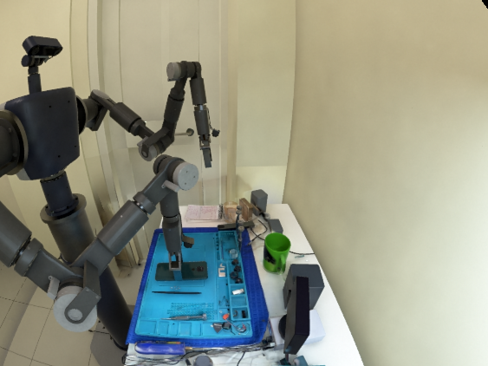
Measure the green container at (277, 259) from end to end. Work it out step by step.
Real span ≈ 13.0 cm
Edge pixels: (271, 272), (279, 233)
Span in pixels = √((279 − 271)² + (272 − 233)²) = 40 px
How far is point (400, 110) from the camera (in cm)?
34.2
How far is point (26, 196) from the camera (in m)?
1.245
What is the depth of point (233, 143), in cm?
104.3
